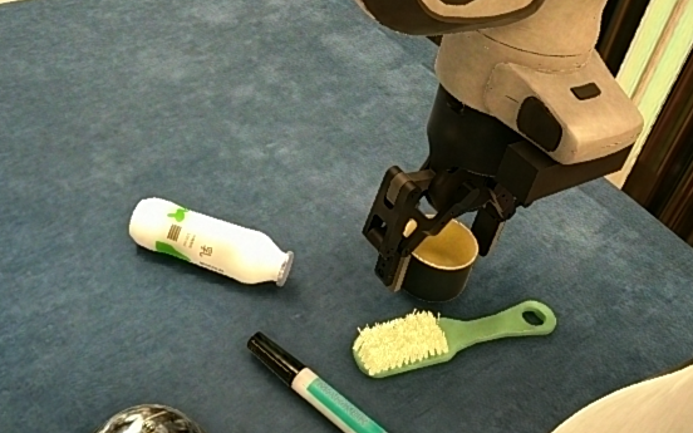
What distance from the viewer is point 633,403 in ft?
0.524

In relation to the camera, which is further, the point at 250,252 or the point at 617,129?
the point at 250,252

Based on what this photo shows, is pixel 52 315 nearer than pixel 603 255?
Yes

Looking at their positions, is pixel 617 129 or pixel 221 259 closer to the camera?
pixel 617 129

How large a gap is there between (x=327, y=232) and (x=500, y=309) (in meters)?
0.148

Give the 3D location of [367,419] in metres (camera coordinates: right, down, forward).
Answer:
(0.013, 0.127, 0.512)

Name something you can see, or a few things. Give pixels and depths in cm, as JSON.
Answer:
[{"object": "white bottle", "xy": [212, 249], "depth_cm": 57.7}, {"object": "light green brush", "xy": [441, 336], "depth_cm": 56.6}]

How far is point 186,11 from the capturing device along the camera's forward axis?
870 millimetres

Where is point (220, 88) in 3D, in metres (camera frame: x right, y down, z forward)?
(-0.121, -0.123, 0.776)

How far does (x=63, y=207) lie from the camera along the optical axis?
24.53 inches

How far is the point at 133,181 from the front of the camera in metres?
0.659

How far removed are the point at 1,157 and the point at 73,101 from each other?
0.314 ft

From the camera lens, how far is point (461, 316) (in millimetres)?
613

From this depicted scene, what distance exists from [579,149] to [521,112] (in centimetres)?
4.0

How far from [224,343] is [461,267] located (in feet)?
0.584

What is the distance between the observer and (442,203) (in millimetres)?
546

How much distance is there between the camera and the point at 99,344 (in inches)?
21.16

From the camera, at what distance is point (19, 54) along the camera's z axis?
29.91 inches
